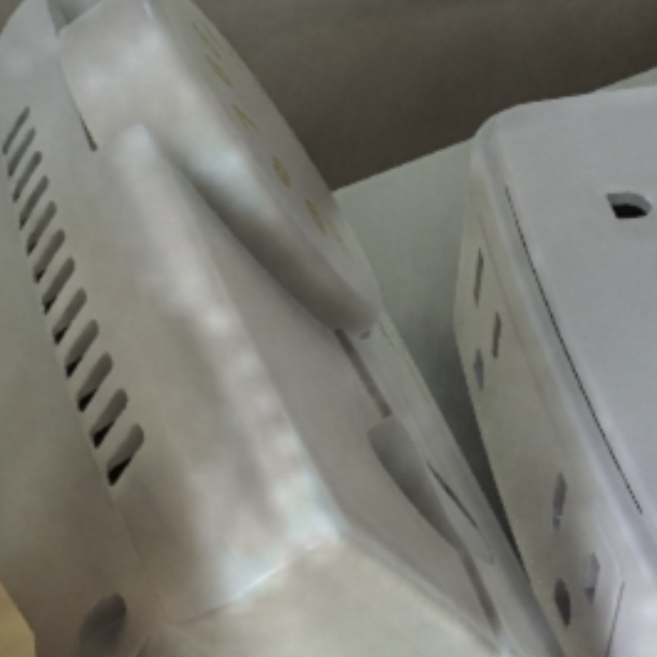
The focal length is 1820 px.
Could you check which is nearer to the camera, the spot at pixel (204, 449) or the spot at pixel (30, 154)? the spot at pixel (204, 449)
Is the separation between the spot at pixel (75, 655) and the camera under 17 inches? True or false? true
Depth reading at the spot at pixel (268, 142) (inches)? approx. 9.0 inches
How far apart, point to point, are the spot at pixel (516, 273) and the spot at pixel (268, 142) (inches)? approx. 1.6 inches
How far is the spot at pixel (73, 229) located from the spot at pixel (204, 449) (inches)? approx. 1.5 inches
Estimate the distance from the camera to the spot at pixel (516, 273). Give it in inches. approx. 9.8 inches
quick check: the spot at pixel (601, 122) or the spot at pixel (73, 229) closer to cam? the spot at pixel (73, 229)
